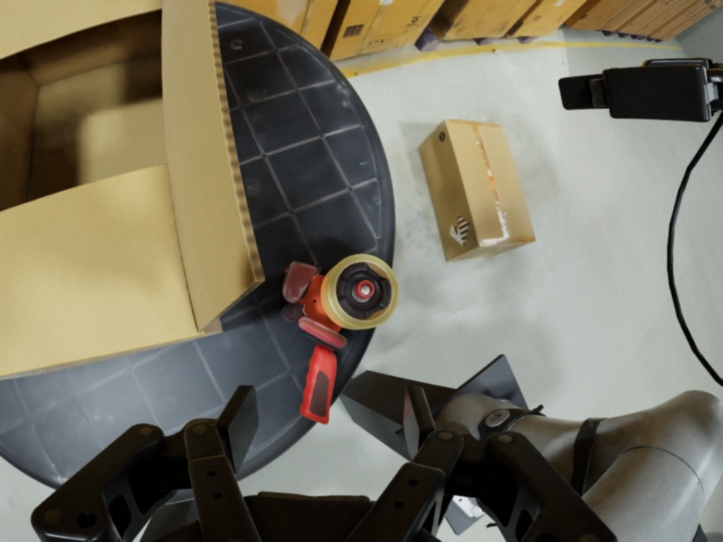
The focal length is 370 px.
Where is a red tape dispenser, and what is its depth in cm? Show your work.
Pixel: (323, 369)
Opposite edges: (301, 262), (329, 408)
Span in the image = sqrt((329 - 301)**2 + (408 - 262)**2) = 149 px
True span ~ 19.2 cm
Distance = focal length * true span / span in the image = 370 * 19.2 / 149 = 47.7 cm
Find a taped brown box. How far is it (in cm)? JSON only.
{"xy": [473, 171], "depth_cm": 123.5}
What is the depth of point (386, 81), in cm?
148.0
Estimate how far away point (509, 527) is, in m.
0.083
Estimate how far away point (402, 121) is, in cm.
145.8
